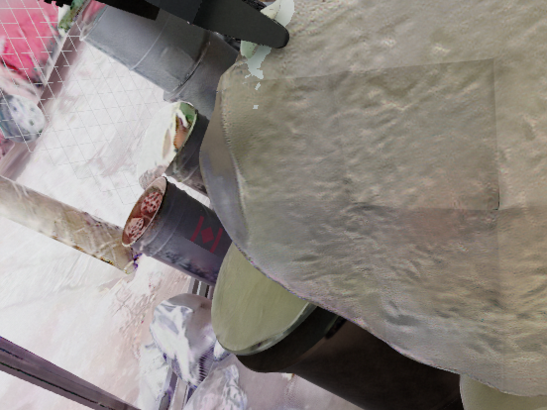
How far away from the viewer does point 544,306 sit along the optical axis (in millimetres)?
586

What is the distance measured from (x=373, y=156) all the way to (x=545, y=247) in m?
0.130

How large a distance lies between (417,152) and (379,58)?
0.216 ft

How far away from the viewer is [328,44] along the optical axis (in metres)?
0.510

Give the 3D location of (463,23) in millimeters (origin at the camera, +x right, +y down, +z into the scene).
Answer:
(113, -108, 501)

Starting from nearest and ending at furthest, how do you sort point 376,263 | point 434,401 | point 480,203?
point 480,203, point 376,263, point 434,401

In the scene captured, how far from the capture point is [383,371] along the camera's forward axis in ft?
4.168

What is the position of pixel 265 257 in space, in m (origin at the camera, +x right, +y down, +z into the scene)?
(-0.006, 0.040, 0.641)

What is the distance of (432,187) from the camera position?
0.543m

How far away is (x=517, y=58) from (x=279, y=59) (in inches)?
5.67

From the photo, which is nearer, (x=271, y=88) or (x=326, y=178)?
(x=271, y=88)

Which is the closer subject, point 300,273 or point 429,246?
point 429,246

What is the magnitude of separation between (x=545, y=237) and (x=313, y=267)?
0.180 metres

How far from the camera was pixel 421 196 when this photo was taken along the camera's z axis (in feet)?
1.797

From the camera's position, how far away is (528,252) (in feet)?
1.827

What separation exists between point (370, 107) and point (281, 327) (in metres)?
0.719

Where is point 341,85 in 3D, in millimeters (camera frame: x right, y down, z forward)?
(42, -74, 522)

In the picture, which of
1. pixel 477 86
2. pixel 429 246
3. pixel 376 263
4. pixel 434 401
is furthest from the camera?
pixel 434 401

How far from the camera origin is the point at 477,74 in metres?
0.500

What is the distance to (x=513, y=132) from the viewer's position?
516 millimetres

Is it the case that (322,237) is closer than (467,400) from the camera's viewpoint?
Yes

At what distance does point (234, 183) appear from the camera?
23.07 inches

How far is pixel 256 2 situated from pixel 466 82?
0.490 ft
